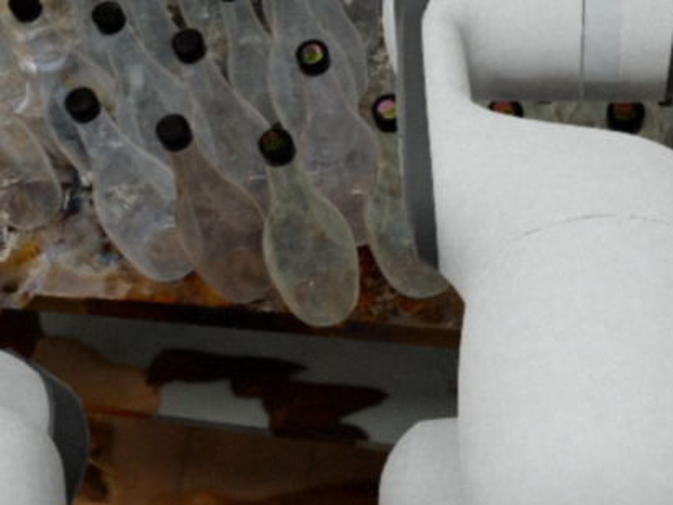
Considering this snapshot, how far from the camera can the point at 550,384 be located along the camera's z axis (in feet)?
1.110

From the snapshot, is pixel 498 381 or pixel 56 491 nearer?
pixel 498 381

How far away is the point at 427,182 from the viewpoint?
463 millimetres

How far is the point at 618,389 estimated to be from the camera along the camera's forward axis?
0.329 meters

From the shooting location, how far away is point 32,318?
5.450 ft

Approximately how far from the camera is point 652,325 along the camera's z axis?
34.4cm

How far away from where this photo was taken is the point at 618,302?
35.1 cm

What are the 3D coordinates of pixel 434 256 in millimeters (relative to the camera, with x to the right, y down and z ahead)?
(42, 2, 473)

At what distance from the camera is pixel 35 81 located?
4.071 feet

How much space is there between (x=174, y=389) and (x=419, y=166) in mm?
1156

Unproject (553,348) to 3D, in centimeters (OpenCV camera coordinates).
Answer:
(6.8, 3.0, 34.6)

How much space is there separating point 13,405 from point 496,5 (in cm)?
33.9

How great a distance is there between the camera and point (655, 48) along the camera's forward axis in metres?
0.568

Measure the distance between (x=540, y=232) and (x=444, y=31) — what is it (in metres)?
0.197

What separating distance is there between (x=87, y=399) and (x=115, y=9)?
73.4 centimetres

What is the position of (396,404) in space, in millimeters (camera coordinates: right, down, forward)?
(81, 205, 1508)

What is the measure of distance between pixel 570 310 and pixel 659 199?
0.214 feet

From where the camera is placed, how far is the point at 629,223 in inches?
14.88
